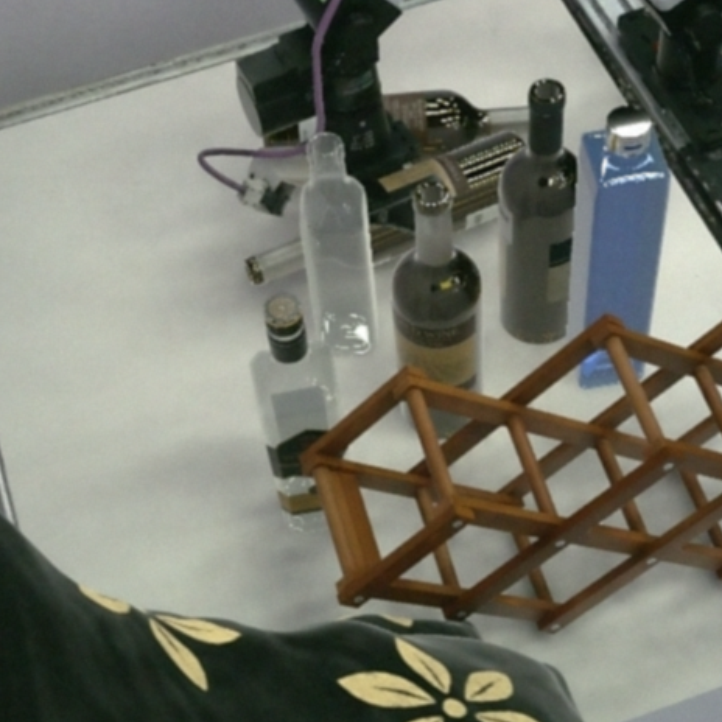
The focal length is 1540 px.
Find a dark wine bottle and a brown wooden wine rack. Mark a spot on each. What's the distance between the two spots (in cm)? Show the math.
Dark wine bottle: at (550, 209), depth ≈ 126.2 cm
Brown wooden wine rack: at (444, 523), depth ≈ 105.8 cm
Difference in the image plane ≈ 25.6 cm
Depth difference = 126.2 - 105.8 = 20.4 cm
Distance = √(difference in the image plane² + depth difference²) = √(25.6² + 20.4²) = 32.7 cm
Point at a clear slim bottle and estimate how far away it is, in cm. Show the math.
Pixel: (329, 241)
Opposite edges: (303, 248), (370, 241)
Span in pixels = √((370 - 303)² + (248 - 241)²) = 67 px
True span ≈ 5.7 cm
Distance from the camera = focal length · true span / span in pixels = 1540 · 5.7 / 67 = 131.0 cm
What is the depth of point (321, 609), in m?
1.280
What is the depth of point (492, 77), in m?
1.622
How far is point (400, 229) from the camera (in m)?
1.411
